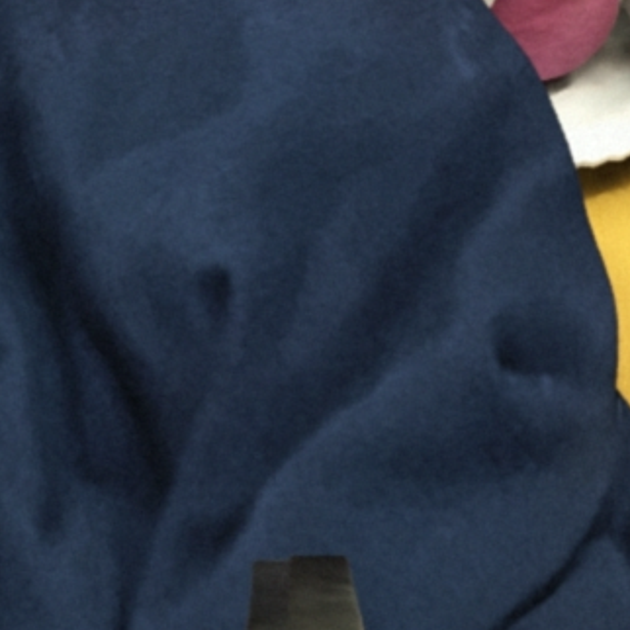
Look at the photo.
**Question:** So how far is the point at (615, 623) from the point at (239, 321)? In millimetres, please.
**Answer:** It's about 79 millimetres.

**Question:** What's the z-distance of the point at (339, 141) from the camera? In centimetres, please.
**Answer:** Approximately 18.4 centimetres.

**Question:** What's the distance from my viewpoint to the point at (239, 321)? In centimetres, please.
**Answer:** It's roughly 15.5 centimetres from the lens.

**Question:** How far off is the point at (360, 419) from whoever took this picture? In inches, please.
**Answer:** I'd estimate 6.1 inches.

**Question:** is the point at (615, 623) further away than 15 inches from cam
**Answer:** No.

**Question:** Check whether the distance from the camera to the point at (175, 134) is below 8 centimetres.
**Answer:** No.

